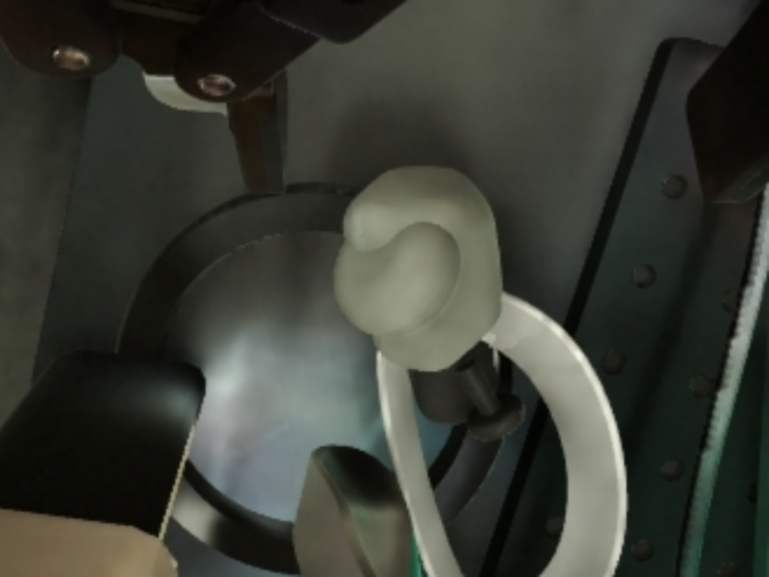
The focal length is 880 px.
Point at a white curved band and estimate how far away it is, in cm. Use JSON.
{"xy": [428, 293], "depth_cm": 18.6}
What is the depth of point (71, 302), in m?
0.253
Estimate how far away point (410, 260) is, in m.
0.188
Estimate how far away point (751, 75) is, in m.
0.138
